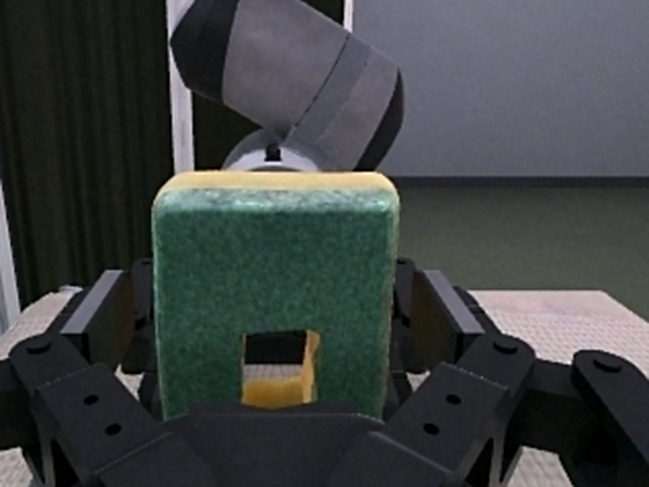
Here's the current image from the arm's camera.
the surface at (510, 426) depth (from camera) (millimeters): 120
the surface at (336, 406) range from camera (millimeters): 102
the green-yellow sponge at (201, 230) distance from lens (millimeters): 130
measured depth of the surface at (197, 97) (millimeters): 1184
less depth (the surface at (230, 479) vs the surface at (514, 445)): surface at (230, 479)
